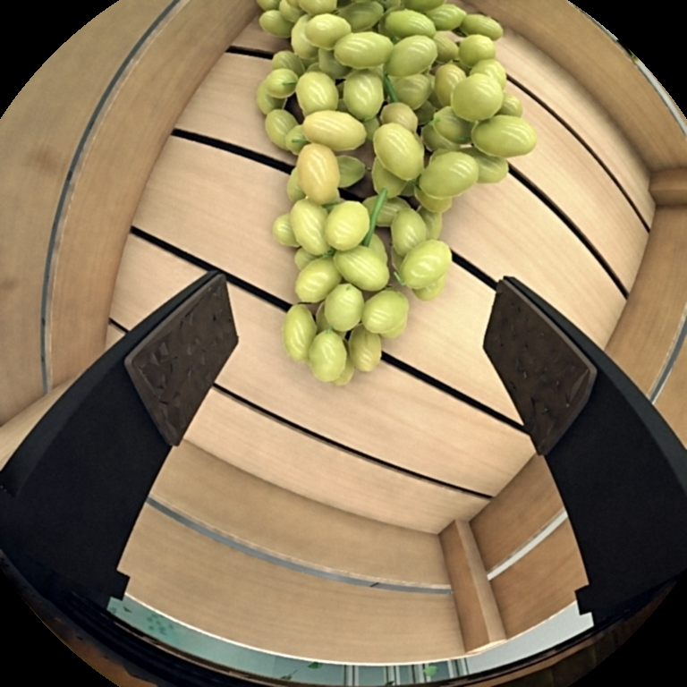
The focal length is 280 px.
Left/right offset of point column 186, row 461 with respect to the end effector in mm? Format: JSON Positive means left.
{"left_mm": 125}
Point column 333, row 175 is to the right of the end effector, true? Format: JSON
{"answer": false}
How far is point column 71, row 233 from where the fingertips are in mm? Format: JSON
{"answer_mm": 165}
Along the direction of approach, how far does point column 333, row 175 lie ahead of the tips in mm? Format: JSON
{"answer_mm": 43}
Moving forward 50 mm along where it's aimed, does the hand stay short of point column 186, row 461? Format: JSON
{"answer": false}
